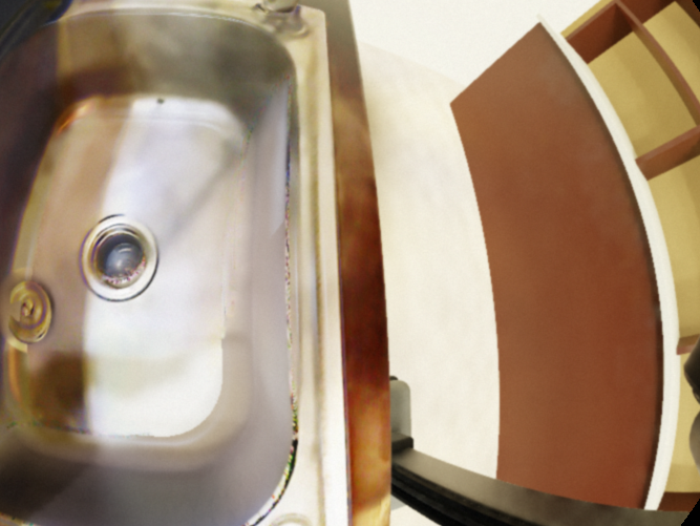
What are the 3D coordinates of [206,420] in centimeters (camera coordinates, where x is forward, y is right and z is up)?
(30.4, -16.9, -19.1)

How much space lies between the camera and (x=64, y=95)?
253mm

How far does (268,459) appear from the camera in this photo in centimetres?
21.4

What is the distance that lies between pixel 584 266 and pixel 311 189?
1.248 meters

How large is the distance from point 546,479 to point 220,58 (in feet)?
5.826

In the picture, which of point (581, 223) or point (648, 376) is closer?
point (648, 376)

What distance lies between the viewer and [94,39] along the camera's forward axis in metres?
0.206

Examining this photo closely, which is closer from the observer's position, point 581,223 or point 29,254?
point 29,254

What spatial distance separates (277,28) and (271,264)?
10.76 inches

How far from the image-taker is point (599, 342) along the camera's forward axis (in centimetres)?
89.6

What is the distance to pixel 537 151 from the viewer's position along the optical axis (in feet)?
3.917

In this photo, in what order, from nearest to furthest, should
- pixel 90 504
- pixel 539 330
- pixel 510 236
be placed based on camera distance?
pixel 90 504
pixel 539 330
pixel 510 236

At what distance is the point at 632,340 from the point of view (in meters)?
0.766

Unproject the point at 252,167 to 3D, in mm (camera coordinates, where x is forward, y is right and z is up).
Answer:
(390, -133, 131)

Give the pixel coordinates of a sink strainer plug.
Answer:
(33, 314)

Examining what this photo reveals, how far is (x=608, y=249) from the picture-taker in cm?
89.5

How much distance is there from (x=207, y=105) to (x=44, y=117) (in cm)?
26.3

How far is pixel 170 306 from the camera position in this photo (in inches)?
12.66
